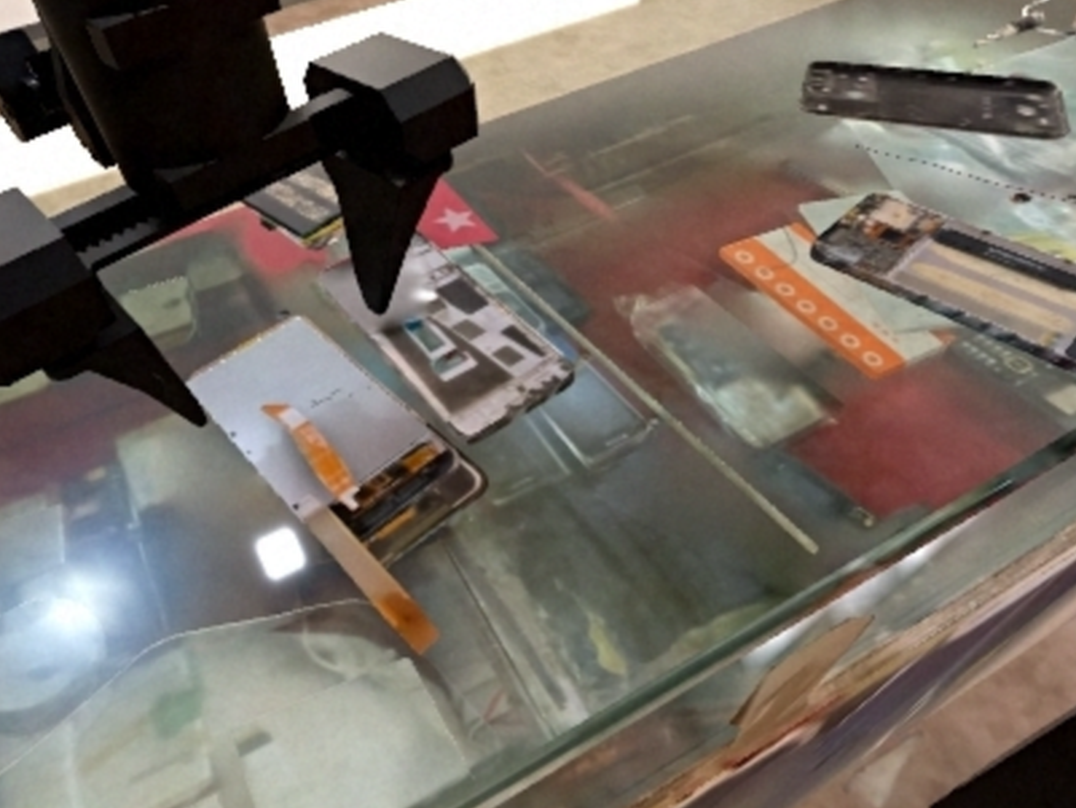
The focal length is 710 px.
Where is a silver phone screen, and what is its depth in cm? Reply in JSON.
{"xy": [401, 446], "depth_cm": 30.8}
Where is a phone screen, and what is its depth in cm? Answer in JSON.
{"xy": [449, 495], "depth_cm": 29.2}
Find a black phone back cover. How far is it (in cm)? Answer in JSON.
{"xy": [838, 89], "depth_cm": 48.1}
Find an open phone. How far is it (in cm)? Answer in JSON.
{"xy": [940, 250], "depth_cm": 36.1}
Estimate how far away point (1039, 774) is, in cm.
75.6
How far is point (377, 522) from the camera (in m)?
0.285
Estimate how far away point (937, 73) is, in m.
0.477
